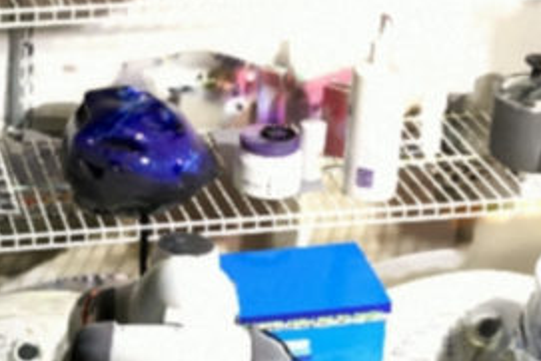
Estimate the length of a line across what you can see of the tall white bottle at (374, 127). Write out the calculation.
Physical span ≈ 29.2 cm
Endpoints: (367, 201), (386, 10)
Span in pixels = √((386 - 367)² + (201 - 10)²) = 192 px
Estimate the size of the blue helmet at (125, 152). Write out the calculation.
Physical span ≈ 22.4 cm
Endpoints: (84, 93), (166, 211)
Span in pixels = √((166 - 84)² + (211 - 93)²) = 144 px
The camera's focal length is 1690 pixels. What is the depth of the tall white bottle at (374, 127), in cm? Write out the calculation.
Depth = focal length · physical span / span in pixels = 1690 · 29.2 / 192 = 257.0 cm
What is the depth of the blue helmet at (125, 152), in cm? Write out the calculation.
Depth = focal length · physical span / span in pixels = 1690 · 22.4 / 144 = 262.9 cm
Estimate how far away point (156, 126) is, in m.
2.464
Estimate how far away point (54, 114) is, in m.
2.703
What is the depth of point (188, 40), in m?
2.689
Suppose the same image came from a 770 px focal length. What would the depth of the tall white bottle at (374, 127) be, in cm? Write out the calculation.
Depth = focal length · physical span / span in pixels = 770 · 29.2 / 192 = 117.1 cm
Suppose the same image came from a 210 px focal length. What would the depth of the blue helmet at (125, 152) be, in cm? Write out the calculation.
Depth = focal length · physical span / span in pixels = 210 · 22.4 / 144 = 32.7 cm
